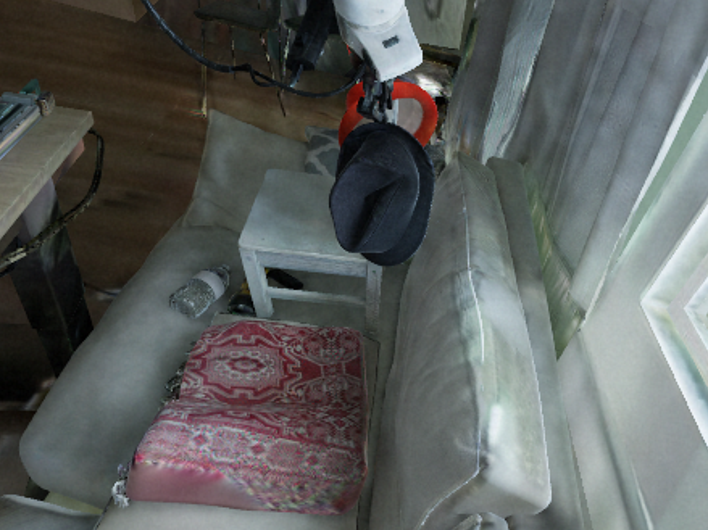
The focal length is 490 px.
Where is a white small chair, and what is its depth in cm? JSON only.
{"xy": [305, 231], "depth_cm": 103.2}
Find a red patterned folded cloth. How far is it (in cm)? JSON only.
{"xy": [295, 440], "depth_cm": 79.1}
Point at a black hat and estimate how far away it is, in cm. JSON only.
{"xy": [376, 155], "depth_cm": 80.3}
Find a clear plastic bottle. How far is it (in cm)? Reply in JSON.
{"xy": [181, 298], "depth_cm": 106.1}
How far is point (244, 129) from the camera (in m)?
1.371
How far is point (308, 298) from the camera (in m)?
1.122
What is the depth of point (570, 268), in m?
1.149
